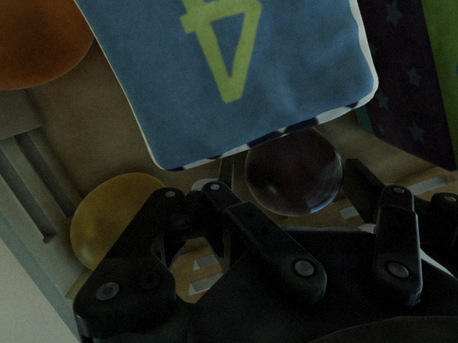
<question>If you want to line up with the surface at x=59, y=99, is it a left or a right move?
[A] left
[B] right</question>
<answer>[A]</answer>
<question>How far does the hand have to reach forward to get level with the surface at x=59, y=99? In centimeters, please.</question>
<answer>0.5 centimeters.</answer>
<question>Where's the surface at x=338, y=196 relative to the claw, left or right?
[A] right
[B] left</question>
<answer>[A]</answer>
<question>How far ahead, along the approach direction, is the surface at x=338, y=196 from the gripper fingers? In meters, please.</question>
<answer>0.006 meters.</answer>
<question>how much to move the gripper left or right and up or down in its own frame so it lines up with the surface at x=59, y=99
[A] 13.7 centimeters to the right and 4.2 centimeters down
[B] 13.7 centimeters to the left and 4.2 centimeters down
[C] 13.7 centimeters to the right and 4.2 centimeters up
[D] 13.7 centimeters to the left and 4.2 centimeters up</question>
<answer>[D]</answer>
